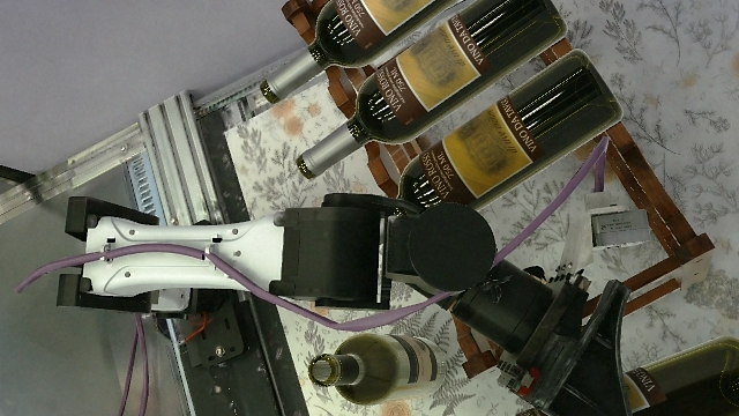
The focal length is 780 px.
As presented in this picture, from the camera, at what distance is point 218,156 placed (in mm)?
1160

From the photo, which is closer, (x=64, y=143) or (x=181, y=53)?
(x=181, y=53)

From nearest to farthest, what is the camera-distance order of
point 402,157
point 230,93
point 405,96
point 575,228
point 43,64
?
1. point 575,228
2. point 405,96
3. point 402,157
4. point 43,64
5. point 230,93

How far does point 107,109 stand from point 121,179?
0.358ft

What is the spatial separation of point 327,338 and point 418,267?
0.57 m

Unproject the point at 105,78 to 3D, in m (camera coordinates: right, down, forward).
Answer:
(-0.373, -0.183, 1.099)

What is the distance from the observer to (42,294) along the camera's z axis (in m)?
1.22

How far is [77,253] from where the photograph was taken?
1205 mm

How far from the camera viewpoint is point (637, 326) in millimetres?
897

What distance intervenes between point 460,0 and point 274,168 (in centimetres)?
35.1

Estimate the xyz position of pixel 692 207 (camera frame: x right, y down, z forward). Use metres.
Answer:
(0.373, -0.001, 0.898)

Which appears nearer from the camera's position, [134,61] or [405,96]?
[405,96]

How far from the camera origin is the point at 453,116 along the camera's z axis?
102.5 cm

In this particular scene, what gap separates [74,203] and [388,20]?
336 millimetres

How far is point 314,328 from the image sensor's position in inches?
41.06

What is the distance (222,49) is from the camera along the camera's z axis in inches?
44.31

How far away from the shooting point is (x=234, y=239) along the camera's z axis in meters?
0.59
